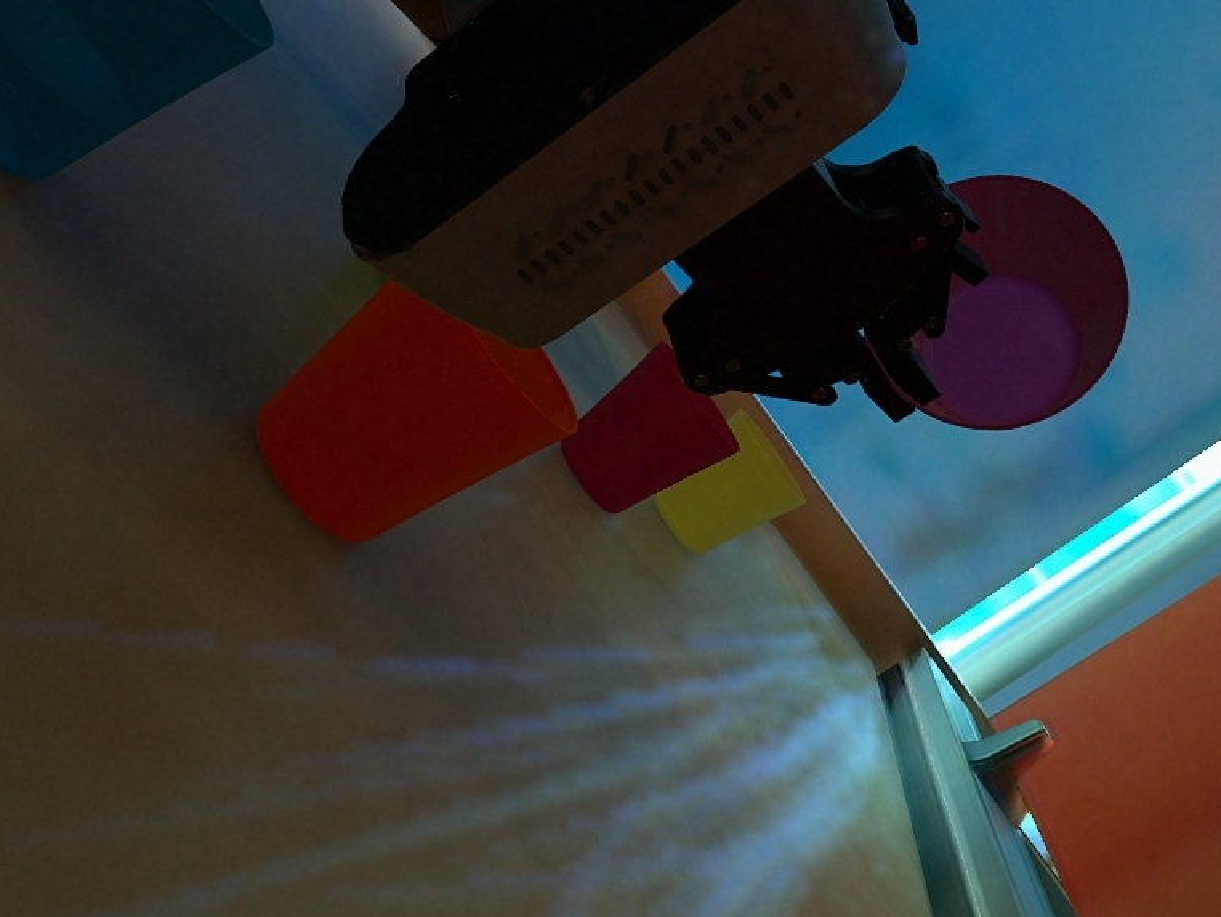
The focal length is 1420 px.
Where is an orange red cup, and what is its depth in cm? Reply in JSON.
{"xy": [441, 419], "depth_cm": 41.9}
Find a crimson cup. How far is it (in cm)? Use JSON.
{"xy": [635, 422], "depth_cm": 76.9}
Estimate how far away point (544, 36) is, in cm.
23.7
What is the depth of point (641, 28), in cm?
22.0
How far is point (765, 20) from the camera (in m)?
0.217
